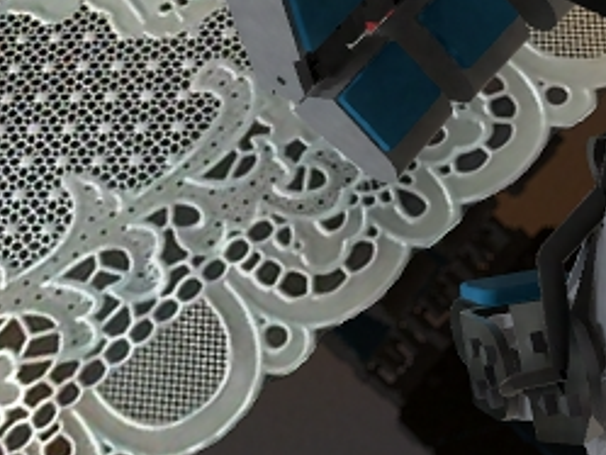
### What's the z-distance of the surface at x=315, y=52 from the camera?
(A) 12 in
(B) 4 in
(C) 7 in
A

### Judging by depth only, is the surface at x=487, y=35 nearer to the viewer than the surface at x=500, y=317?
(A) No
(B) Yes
A

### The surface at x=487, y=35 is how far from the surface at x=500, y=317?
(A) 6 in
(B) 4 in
B

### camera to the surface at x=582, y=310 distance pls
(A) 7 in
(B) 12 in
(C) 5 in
A

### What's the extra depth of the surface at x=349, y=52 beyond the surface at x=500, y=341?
3 in

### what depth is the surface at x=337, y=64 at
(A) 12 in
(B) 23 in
A

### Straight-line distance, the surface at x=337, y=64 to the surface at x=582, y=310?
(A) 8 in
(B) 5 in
B

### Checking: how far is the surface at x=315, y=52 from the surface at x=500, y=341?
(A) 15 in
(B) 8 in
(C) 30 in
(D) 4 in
D

